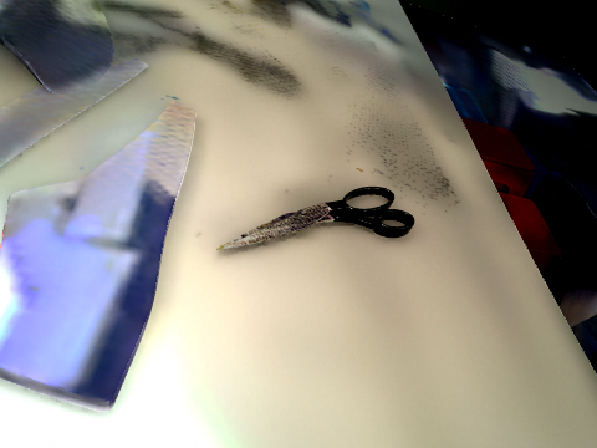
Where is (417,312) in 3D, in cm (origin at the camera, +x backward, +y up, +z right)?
(-59.2, -9.4, 12.6)

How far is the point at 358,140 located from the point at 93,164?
38.5 cm

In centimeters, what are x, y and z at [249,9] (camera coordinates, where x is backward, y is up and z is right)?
(-107.8, 40.7, -9.3)

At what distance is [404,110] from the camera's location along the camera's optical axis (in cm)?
96.6

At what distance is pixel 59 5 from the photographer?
81.5cm

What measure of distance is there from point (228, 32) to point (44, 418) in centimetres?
73.4

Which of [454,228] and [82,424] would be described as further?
[454,228]

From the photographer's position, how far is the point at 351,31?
1172 millimetres

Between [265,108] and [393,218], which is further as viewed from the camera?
[265,108]

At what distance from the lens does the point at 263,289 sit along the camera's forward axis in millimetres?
548

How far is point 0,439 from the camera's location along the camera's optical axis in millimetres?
377

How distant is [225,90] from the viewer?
0.816 meters

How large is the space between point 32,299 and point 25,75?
35.9 centimetres

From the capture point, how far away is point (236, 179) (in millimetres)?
666

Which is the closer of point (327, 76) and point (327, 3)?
point (327, 76)

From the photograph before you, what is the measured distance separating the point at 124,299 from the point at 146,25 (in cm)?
56.5

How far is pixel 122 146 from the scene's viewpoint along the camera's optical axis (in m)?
0.645
